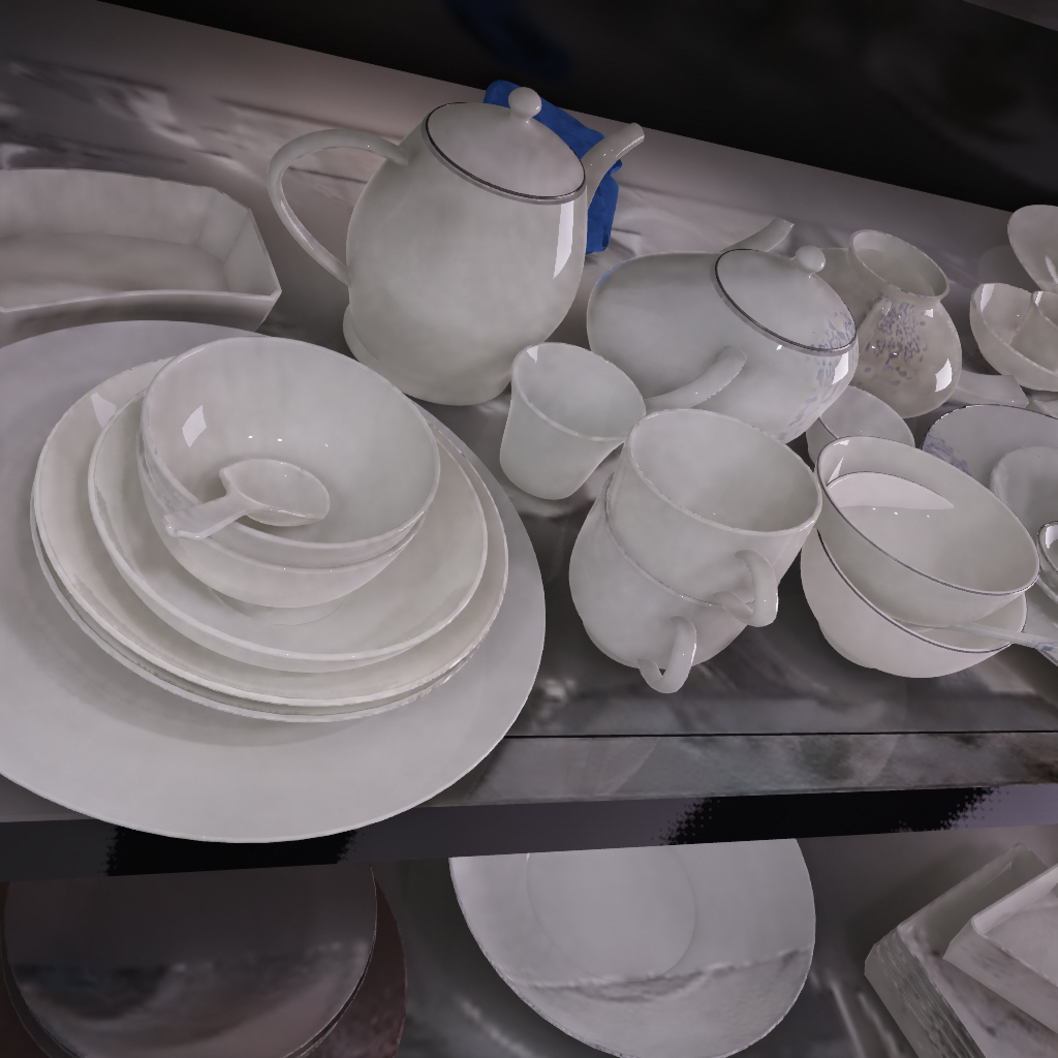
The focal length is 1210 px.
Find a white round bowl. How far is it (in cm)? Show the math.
Location: (845, 603)
Endpoints: (800, 575), (961, 669)
Apparent span = √((961 - 800)² + (669 - 575)²) = 186 px
Real span ≈ 8.9 cm
Distance = focal length × real span / apparent span = 1210 × 8.9 / 186 = 57.9 cm
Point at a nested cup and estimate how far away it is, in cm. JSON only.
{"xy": [723, 493], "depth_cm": 57.3}
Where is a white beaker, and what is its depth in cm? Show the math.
Location: (576, 403)
Endpoints: (502, 466), (608, 360)
Apparent span = √((608 - 502)² + (466 - 360)²) = 150 px
Real span ≈ 7.9 cm
Distance = focal length × real span / apparent span = 1210 × 7.9 / 150 = 63.7 cm
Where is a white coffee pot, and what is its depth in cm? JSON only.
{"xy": [446, 275], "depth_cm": 59.0}
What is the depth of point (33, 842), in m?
0.435
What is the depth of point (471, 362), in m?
0.630
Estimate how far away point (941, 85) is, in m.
1.038
